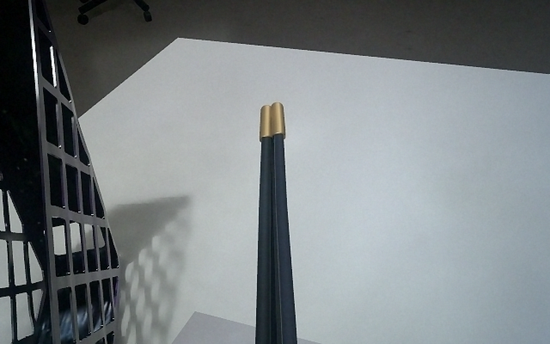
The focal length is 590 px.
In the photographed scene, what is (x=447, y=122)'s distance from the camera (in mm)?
762

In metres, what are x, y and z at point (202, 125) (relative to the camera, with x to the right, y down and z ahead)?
(-0.099, -0.064, 0.800)

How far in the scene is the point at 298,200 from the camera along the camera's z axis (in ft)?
2.141

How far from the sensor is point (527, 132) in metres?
0.731

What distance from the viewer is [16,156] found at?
500 millimetres

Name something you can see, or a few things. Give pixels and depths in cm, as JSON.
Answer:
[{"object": "dark magazine file holder", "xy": [47, 134], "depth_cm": 49.4}]

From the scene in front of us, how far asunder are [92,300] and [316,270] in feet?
0.696

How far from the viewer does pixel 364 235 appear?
600 mm

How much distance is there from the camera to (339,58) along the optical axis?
93.7 cm

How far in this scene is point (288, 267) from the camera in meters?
0.165

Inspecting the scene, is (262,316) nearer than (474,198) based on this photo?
Yes

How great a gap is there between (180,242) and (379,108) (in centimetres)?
34.5

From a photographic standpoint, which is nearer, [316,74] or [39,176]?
[39,176]

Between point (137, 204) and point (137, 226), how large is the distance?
4.0cm

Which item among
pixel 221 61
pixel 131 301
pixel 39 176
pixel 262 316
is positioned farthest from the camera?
pixel 221 61

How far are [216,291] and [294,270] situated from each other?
77 millimetres

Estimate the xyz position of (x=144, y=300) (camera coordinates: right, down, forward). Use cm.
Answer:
(-12.1, 12.0, 54.9)

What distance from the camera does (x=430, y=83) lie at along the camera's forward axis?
33.42 inches
